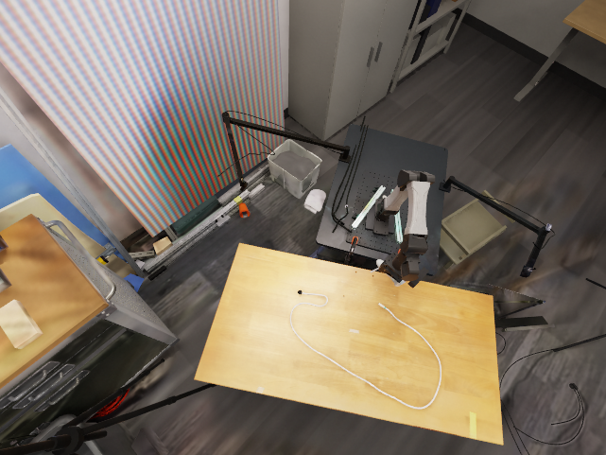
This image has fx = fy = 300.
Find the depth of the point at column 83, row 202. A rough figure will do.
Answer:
~1.4 m
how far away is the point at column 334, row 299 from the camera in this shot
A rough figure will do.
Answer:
~1.3 m
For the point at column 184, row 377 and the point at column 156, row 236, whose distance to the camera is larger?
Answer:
the point at column 156, row 236
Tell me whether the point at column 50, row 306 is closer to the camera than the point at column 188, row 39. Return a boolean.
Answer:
true
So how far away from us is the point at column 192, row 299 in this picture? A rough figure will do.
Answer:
~2.0 m
